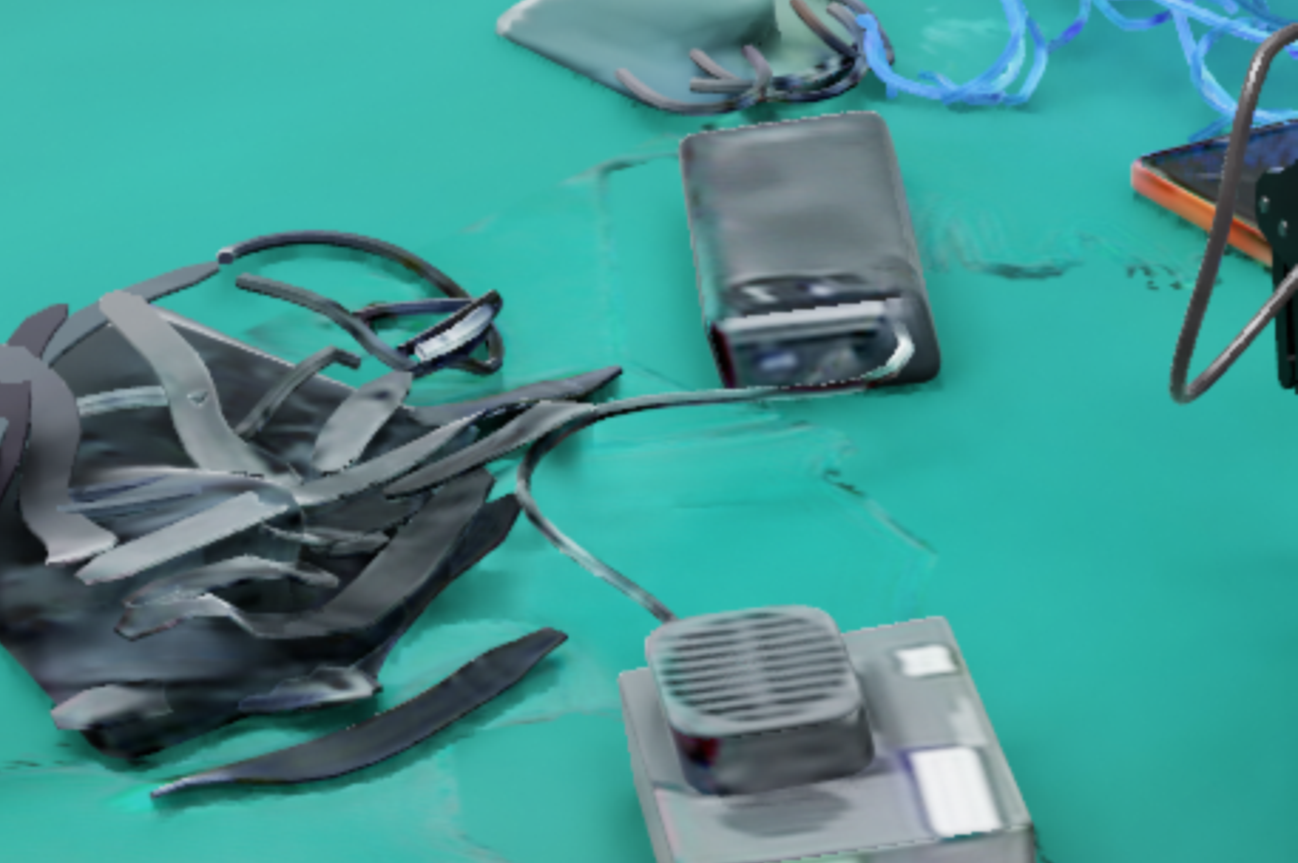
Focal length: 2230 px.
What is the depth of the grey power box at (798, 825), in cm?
43.3
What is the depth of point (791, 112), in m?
0.843
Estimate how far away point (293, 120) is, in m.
0.890
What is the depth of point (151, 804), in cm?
51.2
